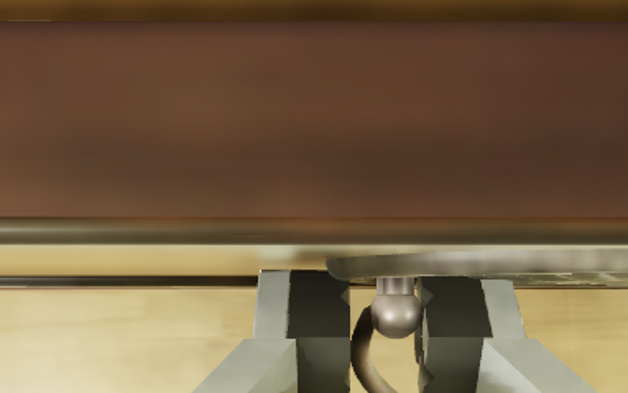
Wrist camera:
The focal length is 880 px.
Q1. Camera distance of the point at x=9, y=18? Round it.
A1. 18 centimeters

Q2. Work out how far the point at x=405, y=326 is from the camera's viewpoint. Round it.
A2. 13 centimeters

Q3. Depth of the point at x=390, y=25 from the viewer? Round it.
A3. 9 centimeters

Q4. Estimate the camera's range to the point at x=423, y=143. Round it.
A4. 8 centimeters

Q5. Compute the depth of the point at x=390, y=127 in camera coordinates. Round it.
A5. 8 centimeters

